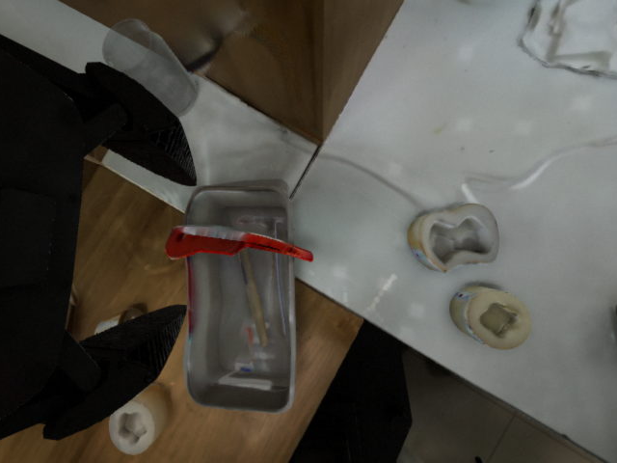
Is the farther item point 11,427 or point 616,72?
point 616,72

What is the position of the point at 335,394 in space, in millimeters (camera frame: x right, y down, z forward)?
(76, 512, 762)

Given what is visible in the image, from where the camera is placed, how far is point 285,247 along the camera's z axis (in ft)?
0.846

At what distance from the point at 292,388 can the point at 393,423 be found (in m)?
0.634

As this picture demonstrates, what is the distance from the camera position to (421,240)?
0.948ft

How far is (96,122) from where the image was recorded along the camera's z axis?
8.0cm

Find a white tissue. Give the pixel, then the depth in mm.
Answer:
(587, 25), 320 mm

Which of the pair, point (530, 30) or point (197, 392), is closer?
point (197, 392)

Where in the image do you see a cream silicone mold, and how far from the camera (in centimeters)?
(490, 324), 29.3 centimeters

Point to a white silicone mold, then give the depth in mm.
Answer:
[445,229], 307 mm

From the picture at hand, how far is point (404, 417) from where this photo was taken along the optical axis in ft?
2.308

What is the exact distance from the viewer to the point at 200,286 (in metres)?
0.282

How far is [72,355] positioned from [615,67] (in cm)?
56.1

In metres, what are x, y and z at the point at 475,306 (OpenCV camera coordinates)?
(0.182, 0.083, 0.283)

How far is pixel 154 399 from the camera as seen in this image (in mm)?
304

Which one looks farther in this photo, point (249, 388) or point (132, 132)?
point (249, 388)

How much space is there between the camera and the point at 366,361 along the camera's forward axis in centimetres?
76.5

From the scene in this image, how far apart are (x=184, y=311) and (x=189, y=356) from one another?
0.149 meters

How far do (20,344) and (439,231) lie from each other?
0.343m

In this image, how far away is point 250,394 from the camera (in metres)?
0.277
